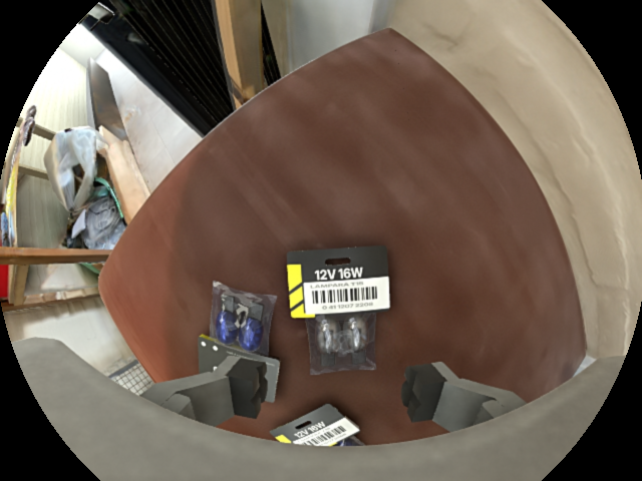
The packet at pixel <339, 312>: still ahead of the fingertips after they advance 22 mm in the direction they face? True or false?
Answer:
true
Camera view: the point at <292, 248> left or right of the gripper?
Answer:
Left, no doubt.
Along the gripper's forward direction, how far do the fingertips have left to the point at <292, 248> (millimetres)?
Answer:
Something like 58 mm.
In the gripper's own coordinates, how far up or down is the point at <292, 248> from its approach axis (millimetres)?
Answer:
In the tool frame, the vertical correction needed to align with the point at <292, 248> is 52 mm up.
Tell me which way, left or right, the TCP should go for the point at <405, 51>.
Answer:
Right, I think.
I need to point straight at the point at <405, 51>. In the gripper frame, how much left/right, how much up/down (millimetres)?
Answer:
Move 67 mm to the right and 225 mm up.
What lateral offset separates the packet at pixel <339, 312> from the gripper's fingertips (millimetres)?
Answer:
About 3 mm to the right, I think.
